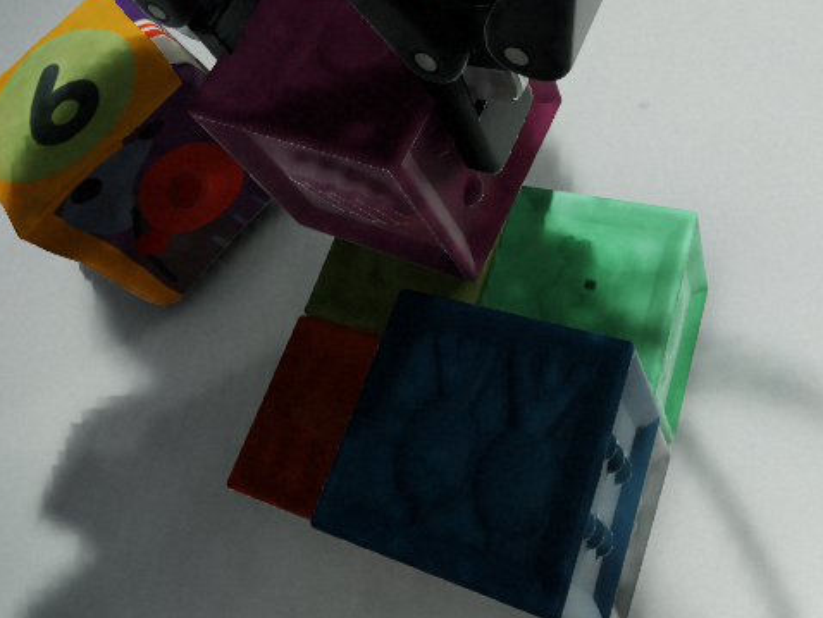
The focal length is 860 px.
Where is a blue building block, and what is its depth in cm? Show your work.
Pixel: (479, 403)
Edges: (454, 583), (555, 323)
Size in pixels = √((555 − 454)² + (583 − 323)²) = 279 px
Actual size ≈ 5.3 cm
Depth = focal length × actual size ÷ size in pixels = 860 × 5.3 ÷ 279 = 16.3 cm
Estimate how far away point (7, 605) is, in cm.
30.7
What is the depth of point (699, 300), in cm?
27.4
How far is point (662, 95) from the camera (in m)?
0.321
